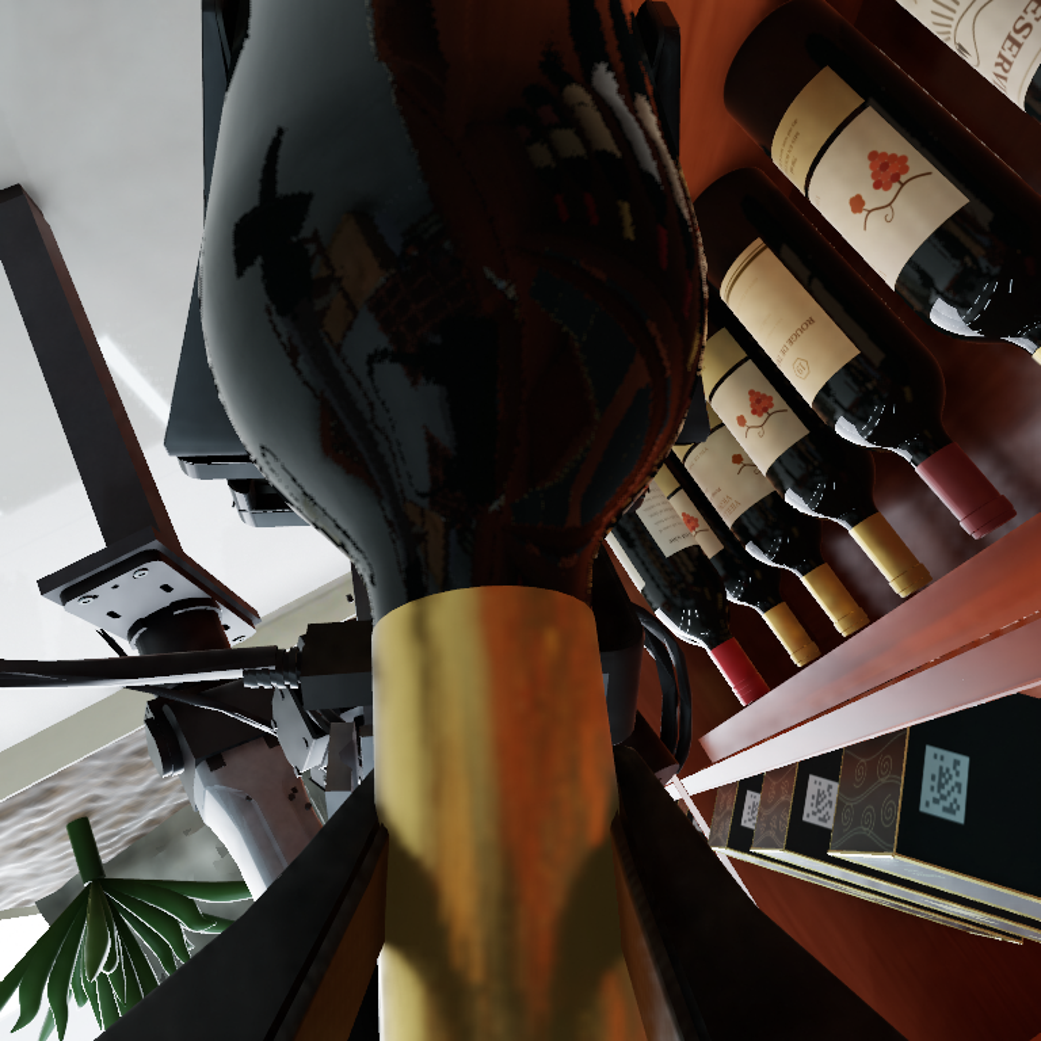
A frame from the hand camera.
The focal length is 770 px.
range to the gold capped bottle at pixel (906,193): 386 mm.
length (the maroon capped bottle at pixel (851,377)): 289 mm.
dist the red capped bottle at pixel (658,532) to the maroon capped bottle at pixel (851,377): 254 mm.
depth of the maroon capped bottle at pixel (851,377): 477 mm.
